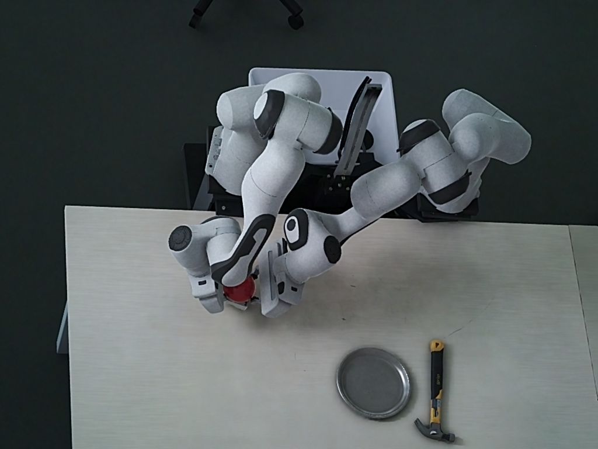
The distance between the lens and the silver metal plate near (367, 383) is 4.23 m.
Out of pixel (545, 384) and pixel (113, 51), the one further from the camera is pixel (113, 51).
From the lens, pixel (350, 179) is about 4.58 m away.
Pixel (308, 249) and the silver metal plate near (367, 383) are 0.42 m apart.
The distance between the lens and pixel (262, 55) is 5.64 m.
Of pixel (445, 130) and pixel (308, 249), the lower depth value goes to pixel (308, 249).
